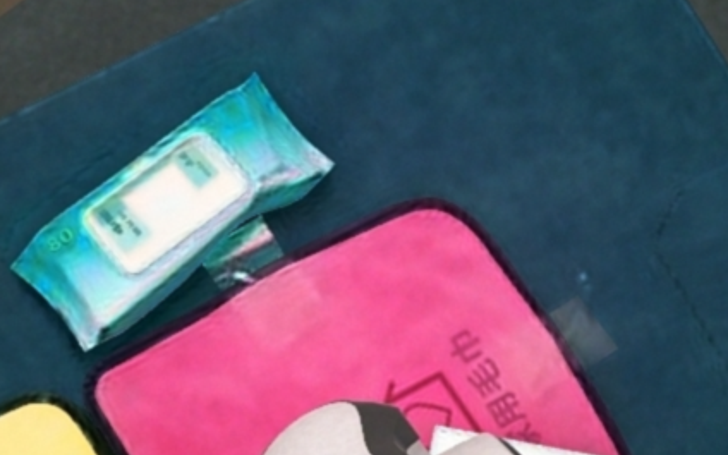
Give me the depth of pixel [660, 442]. Give it in metres.
Roughly 2.34 m
What's the depth to pixel [462, 4]? Give it in metres.
Roughly 2.46 m
how far apart pixel [656, 48] and the teal wet wipes pack at [146, 239]
Give it in metres.
Roughly 0.39 m
